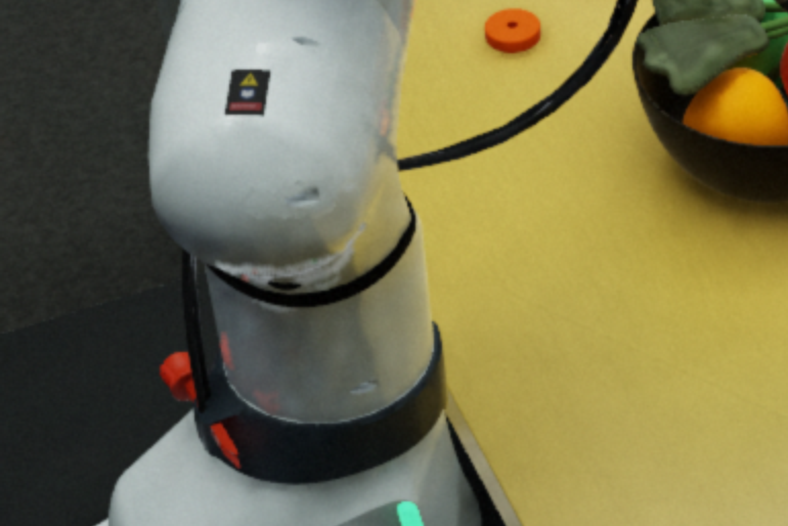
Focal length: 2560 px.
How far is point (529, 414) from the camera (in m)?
1.405
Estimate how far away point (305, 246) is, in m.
1.132
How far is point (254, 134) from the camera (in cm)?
110.4
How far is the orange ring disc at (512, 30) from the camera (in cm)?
165.9
